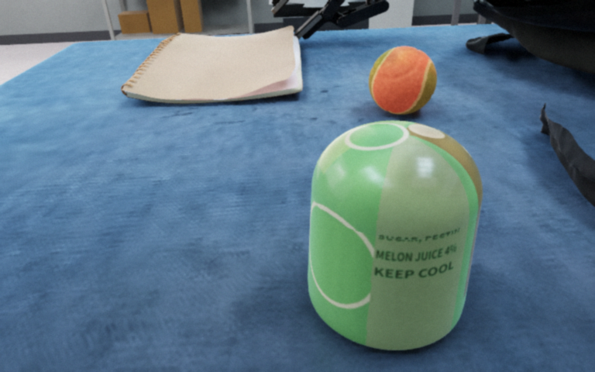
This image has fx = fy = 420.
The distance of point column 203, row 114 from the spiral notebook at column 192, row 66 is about 8.4 centimeters.
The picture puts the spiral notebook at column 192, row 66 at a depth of 37.5 centimeters.
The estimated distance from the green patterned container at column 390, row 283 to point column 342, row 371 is 3.3 centimeters.
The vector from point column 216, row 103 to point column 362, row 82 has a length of 13.0 centimeters.
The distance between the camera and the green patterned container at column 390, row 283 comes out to 11.7 centimeters.
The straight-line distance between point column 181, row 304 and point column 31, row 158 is 17.4 centimeters.
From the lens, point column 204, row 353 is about 13.4 centimeters away.
